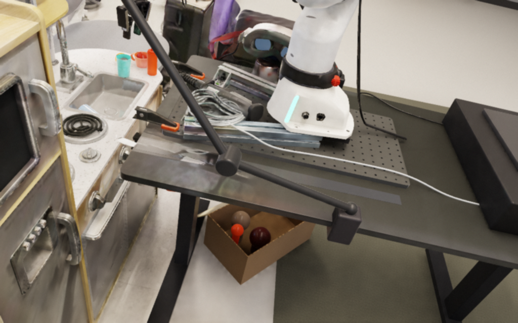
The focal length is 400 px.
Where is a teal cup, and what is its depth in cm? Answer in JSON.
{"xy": [122, 67], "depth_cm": 133.1}
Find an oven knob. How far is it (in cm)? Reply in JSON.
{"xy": [96, 202], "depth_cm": 99.3}
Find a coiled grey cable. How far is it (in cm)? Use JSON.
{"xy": [238, 116], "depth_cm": 95.0}
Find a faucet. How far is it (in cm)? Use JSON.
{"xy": [63, 39], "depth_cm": 116.8}
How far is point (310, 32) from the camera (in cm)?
85.2
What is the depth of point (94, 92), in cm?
133.8
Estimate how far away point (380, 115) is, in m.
1.184
